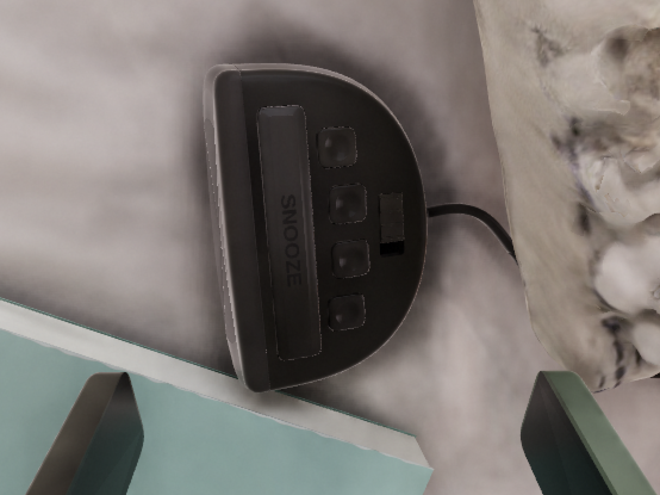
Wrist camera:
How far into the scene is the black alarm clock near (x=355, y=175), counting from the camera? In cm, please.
13.4 centimetres
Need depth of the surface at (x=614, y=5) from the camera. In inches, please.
3.1 inches
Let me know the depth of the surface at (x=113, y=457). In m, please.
0.087 metres
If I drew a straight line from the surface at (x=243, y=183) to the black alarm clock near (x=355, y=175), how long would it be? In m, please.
0.031 metres
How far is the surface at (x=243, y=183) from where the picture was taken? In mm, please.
125 millimetres
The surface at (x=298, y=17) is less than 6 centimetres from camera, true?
No
